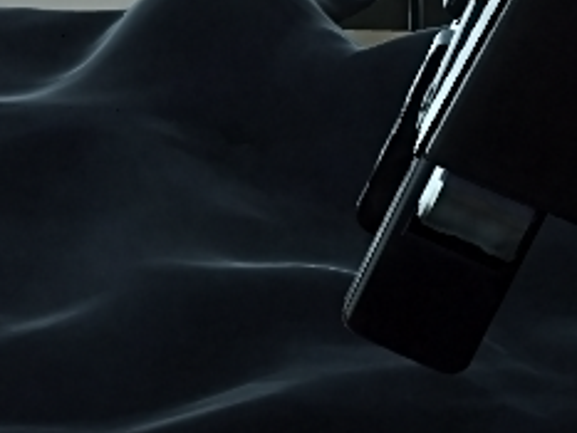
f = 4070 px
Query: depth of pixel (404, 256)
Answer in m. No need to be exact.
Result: 0.65 meters.
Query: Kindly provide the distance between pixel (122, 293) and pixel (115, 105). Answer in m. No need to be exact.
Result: 0.09 meters.
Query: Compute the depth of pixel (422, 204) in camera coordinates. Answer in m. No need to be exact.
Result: 0.63 meters.
